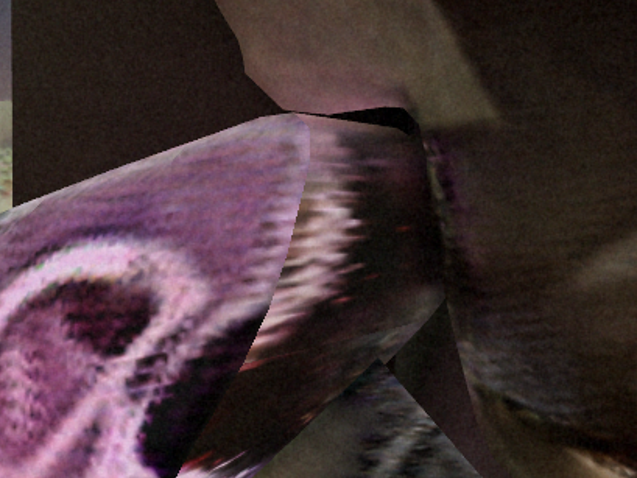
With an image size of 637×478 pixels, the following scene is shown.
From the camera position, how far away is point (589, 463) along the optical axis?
380 millimetres

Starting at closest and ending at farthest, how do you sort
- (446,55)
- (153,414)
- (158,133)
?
(153,414)
(446,55)
(158,133)

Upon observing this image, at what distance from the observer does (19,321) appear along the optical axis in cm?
29.6

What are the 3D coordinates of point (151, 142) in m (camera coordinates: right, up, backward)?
(-0.041, 0.024, -0.410)

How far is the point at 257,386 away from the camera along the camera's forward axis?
0.289 meters

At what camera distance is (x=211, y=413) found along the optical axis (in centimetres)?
27.1

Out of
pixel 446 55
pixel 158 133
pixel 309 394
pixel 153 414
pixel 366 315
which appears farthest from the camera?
pixel 158 133

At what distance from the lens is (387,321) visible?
0.359 m

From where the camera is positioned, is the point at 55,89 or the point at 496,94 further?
the point at 55,89

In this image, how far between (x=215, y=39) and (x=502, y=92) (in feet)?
0.248

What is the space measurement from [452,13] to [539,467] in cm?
10.6

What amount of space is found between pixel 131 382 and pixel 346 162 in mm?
80

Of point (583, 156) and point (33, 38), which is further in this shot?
point (33, 38)

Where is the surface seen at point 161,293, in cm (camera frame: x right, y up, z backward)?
(-2.7, -0.9, -28.6)

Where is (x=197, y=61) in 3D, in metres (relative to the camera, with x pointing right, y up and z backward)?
(-0.029, 0.042, -0.402)

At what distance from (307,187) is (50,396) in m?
0.063

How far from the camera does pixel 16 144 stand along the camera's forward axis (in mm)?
419

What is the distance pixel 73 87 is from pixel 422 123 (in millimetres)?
92

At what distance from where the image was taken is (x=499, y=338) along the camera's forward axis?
0.371m

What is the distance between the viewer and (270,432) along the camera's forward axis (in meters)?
0.307

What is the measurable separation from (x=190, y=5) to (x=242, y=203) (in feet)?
0.372

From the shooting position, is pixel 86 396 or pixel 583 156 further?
pixel 583 156

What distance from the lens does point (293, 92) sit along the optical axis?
1.290ft
